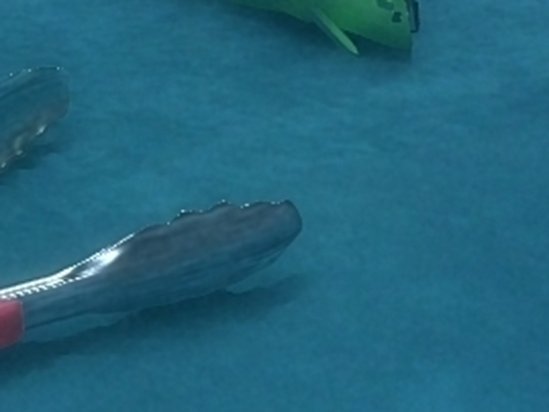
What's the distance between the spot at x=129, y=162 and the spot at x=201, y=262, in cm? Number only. 10.2
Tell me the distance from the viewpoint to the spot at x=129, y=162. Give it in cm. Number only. 47.9
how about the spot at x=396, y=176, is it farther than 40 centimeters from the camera Yep.
